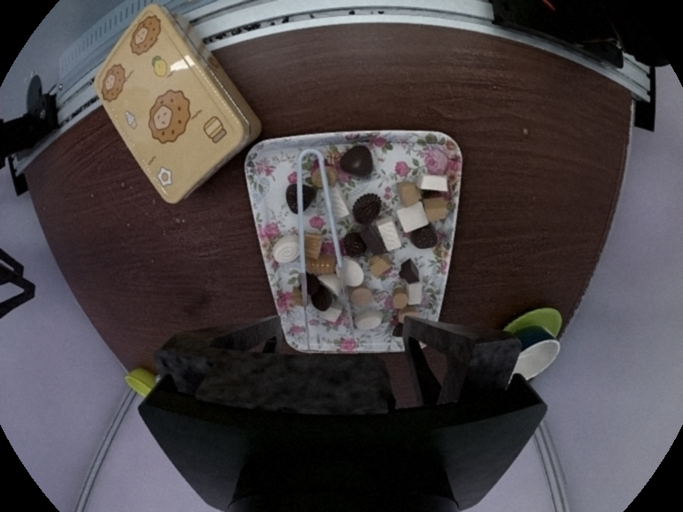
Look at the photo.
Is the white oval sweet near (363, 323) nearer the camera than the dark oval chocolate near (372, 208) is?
nope
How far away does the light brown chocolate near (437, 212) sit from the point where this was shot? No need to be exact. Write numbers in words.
twenty-five centimetres
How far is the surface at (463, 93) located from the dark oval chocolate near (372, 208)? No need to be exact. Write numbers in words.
fifteen centimetres
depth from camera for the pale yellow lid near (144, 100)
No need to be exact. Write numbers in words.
seventeen centimetres
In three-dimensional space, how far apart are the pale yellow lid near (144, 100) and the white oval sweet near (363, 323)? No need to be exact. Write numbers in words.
thirty-six centimetres
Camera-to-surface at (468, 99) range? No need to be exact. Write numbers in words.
twenty-one centimetres
